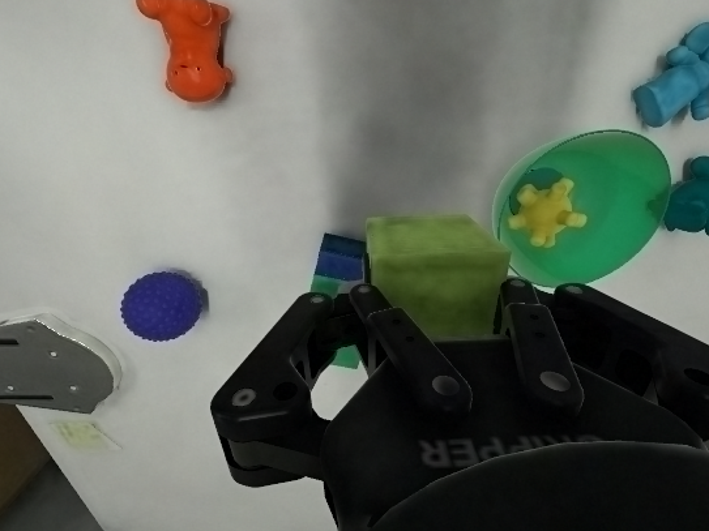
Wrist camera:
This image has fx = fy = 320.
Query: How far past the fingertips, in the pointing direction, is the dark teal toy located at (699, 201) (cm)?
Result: Something like 15.4 centimeters.
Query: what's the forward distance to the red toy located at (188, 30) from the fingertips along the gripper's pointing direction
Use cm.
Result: Approximately 17.2 centimeters.
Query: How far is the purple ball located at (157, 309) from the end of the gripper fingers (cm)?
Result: I'd put it at 32.1 centimeters.
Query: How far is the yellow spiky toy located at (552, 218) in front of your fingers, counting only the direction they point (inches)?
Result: Estimated 5.9 inches.
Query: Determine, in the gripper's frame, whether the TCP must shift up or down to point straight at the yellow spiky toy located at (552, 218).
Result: To aim directly at the yellow spiky toy located at (552, 218), the end effector must shift, in its own frame, down.
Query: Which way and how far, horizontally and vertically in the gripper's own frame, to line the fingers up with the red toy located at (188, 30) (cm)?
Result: The alignment correction needed for the red toy located at (188, 30) in the gripper frame is 17.3 centimeters left and 13.9 centimeters up.
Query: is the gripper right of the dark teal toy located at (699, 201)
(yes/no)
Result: No
